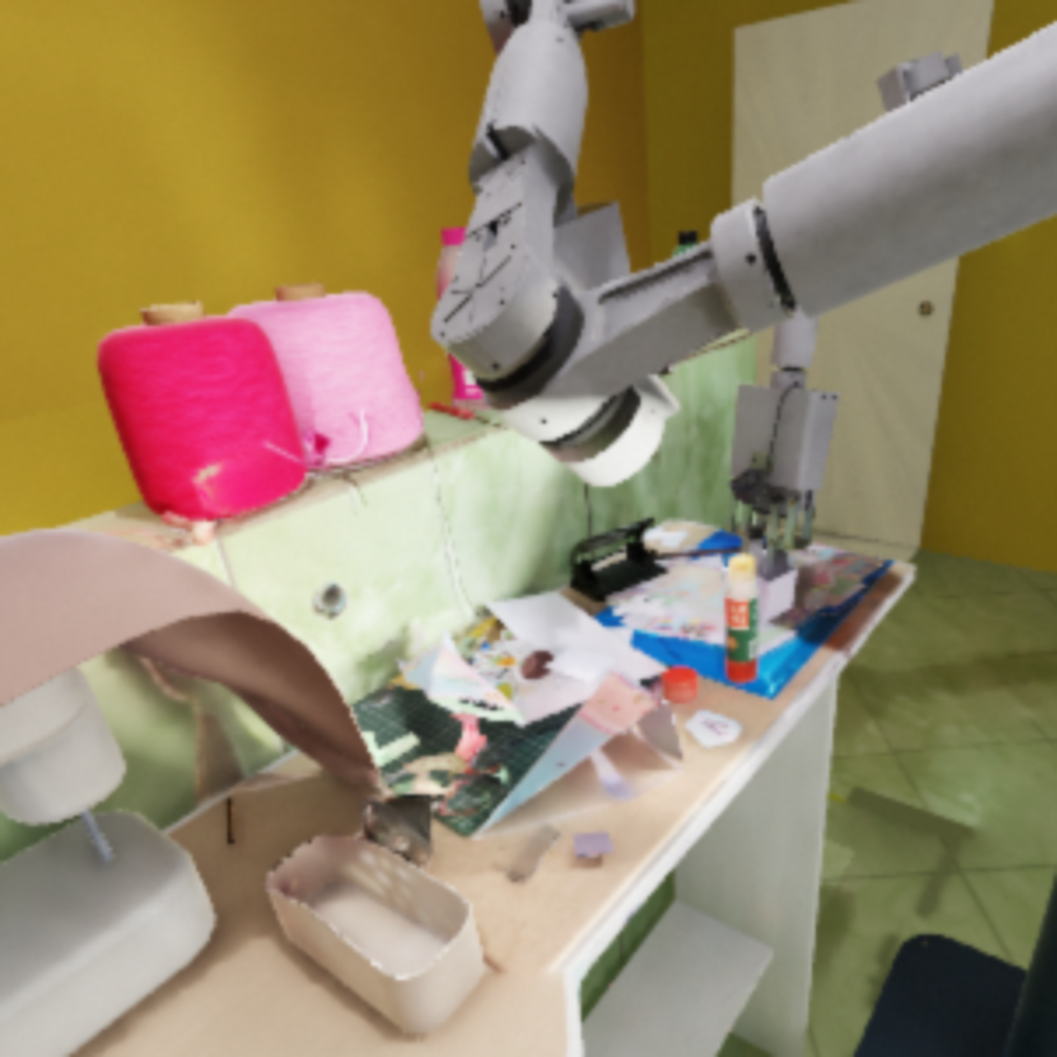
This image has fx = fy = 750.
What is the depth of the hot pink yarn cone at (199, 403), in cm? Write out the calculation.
Actual span ≈ 16.1 cm
Edge pixels: (167, 305), (236, 514)
Span in pixels = √((236 - 167)² + (514 - 305)²) = 220 px
Distance = focal length × actual span / span in pixels = 750 × 16.1 / 220 = 54.9 cm
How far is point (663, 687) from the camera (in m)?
0.70
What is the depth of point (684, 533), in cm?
105.2
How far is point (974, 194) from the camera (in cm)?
26.9
